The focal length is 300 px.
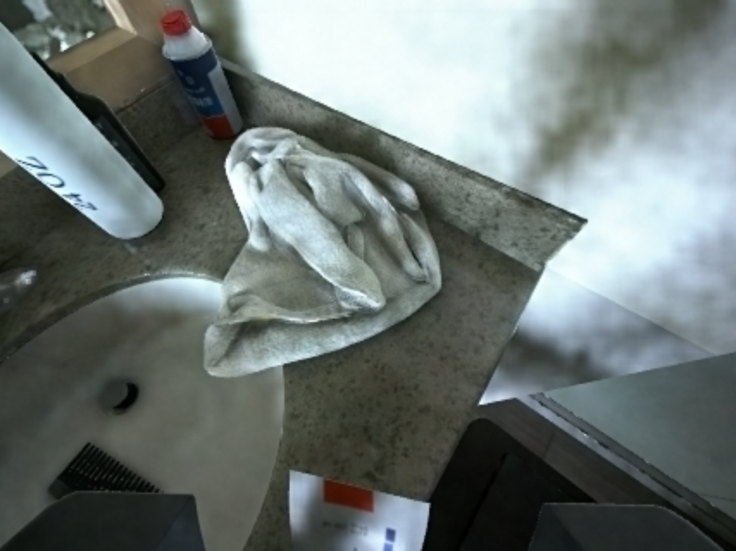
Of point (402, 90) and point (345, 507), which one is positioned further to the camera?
point (402, 90)

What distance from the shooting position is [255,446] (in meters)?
0.364

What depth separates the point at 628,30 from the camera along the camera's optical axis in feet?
0.630

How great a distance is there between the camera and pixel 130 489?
0.352 meters

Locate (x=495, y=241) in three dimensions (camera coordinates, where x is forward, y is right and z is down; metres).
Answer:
(0.371, 0.153, -0.041)

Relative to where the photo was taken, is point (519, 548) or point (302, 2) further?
point (519, 548)

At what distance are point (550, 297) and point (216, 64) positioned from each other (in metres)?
0.540

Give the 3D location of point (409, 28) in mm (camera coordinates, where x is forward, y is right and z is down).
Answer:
(260, 34, -215)

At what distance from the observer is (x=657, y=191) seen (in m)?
0.247

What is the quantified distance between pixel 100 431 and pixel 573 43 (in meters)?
0.671

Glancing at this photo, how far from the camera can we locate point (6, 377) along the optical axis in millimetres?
322

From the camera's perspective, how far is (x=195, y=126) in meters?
0.467

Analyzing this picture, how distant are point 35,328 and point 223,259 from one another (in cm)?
22.6

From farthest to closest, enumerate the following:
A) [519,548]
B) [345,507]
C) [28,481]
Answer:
1. [28,481]
2. [519,548]
3. [345,507]

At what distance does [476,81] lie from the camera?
0.261 meters

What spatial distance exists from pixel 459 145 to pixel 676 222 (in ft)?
0.621

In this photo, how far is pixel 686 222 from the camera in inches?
9.89
